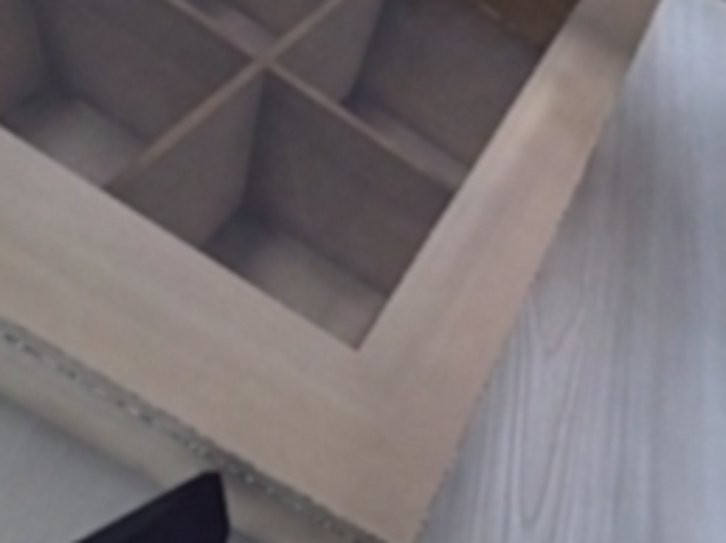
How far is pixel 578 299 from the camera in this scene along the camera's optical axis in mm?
231

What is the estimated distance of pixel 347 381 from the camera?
0.340 feet

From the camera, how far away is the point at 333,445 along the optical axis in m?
0.099

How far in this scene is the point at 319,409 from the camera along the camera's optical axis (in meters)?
0.101

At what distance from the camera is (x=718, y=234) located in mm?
268

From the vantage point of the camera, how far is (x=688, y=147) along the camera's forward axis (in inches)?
11.46

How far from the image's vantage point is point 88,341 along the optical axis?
3.86 inches

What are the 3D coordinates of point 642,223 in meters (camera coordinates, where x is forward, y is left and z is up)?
(0.258, -0.138, 0.023)

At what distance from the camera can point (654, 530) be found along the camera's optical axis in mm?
197

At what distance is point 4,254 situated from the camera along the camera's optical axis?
0.331ft
